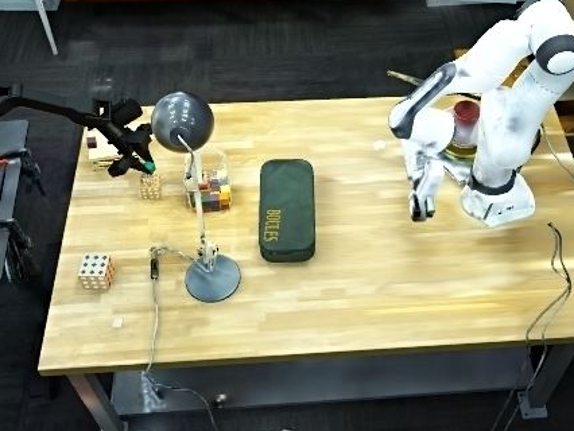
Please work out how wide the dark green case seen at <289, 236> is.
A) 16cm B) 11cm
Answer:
A
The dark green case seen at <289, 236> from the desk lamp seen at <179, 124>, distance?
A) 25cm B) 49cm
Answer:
B
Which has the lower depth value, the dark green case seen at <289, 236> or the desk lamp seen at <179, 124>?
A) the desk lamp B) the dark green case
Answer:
A
